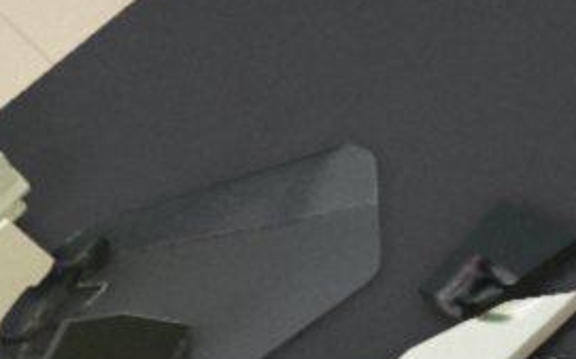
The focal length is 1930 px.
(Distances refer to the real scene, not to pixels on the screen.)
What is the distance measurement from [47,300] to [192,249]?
0.082 metres

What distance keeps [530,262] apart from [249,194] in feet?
0.535

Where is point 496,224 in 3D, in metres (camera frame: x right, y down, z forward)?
(0.103, 0.022, 0.972)

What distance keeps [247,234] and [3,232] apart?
0.503 ft

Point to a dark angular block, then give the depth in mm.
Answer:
(513, 243), 963 mm

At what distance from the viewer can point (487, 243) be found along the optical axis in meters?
0.967

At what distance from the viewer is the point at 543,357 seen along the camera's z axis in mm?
932

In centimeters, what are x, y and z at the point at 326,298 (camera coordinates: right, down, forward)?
(1.9, 6.0, 98.5)

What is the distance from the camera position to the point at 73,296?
1022 mm

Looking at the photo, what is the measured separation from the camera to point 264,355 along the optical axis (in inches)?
38.40

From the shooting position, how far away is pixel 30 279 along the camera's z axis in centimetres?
99.9

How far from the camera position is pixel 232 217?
1029 mm

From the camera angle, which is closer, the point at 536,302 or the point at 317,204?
the point at 536,302

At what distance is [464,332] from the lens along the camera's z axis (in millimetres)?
942

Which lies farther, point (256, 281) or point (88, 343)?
point (256, 281)

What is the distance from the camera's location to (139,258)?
103.0 cm

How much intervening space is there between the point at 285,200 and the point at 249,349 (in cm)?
9.0
